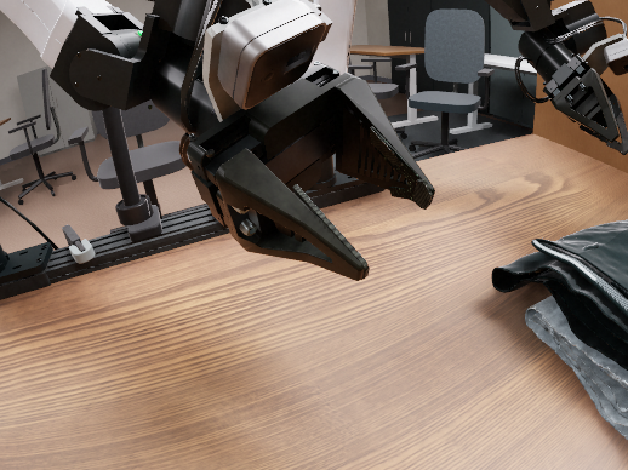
The point at column 346, row 196 and the point at column 399, row 222: distance?
A: 17 inches B: 4 inches C: 2 inches D: 8 inches
B
How much more depth does the point at column 346, row 196 have than the point at column 617, row 68?
A: 4 inches B: 2 inches C: 9 inches
C
Between the point at column 399, row 222 and the point at column 583, row 434, what's closest to the camera?
A: the point at column 583, row 434 B: the point at column 399, row 222
A
